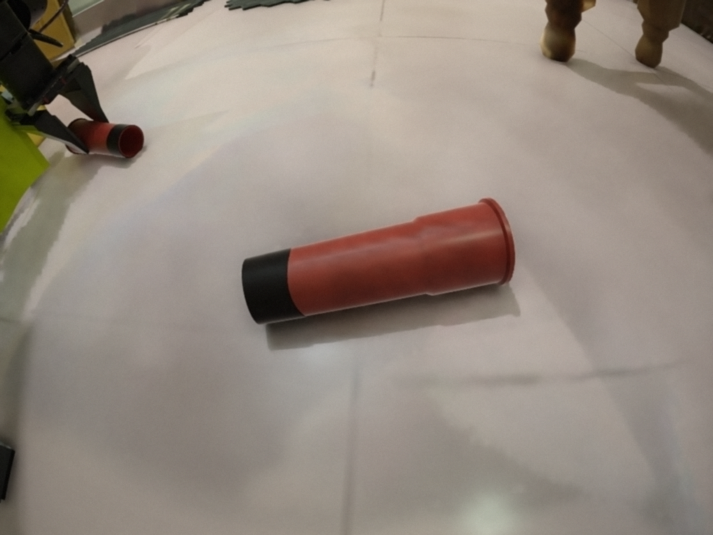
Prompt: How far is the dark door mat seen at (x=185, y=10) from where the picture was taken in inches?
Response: 34.2 inches

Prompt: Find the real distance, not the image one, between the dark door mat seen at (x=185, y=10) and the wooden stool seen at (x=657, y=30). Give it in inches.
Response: 49.2 inches

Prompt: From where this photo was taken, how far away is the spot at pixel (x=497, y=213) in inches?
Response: 6.3 inches

